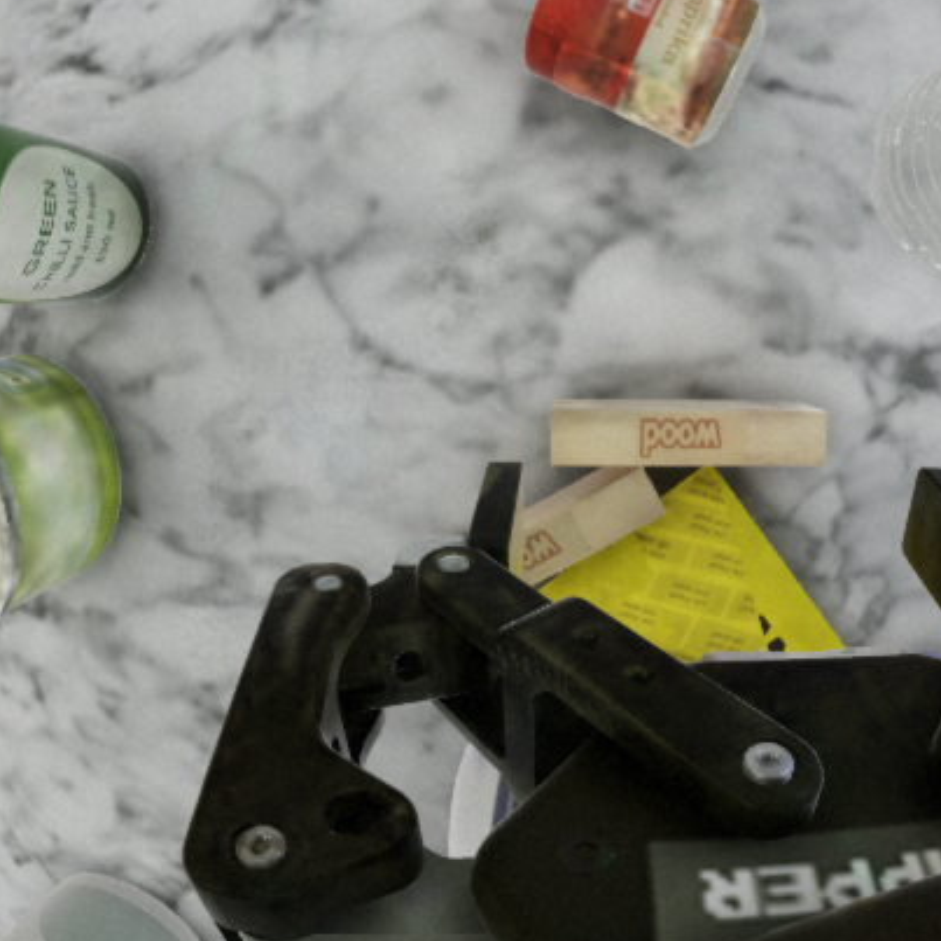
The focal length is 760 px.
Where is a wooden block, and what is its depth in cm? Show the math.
Location: (804, 442)
Edge pixels: (551, 433), (826, 433)
Span in pixels = 826 - 551 = 275 px
Actual span ≈ 7.4 cm
Depth = focal length × actual span / span in pixels = 760 × 7.4 / 275 = 20.5 cm
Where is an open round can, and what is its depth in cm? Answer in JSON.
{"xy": [24, 486], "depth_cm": 17.8}
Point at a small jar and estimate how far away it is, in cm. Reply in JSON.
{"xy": [640, 17], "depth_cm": 15.7}
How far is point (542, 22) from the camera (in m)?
0.162
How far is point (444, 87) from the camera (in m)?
0.202
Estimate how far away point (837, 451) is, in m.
0.222
